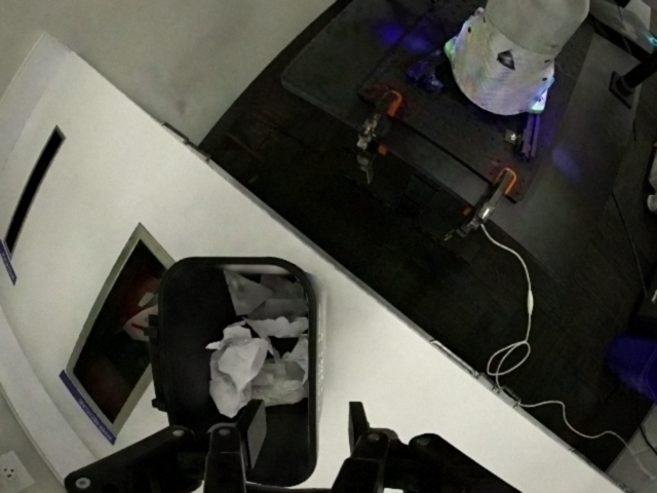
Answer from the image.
Looking at this photo, is the spot at (453,464) or the crumpled white paper at (264,331) farther from where the picture was taken? Answer: the crumpled white paper at (264,331)
I need the actual distance from the spot at (388,202) to the crumpled white paper at (264,331), not the on-screen one. Answer: 904 mm
Measure the spot at (218,465) to the spot at (532,235), straight line. Answer: 496 mm
Compute the norm of the vector from the spot at (430,363) to the spot at (453,464). Answer: 294 mm
What depth would a depth sensor at the camera report for the spot at (430,363)? Answer: 355 mm
State how much farther from the camera the spot at (388,202) is than the spot at (412,477). Answer: 1040 mm
Not the pixel distance, the real one: how far is the spot at (588,485) from the spot at (412,477)? Answer: 558 mm
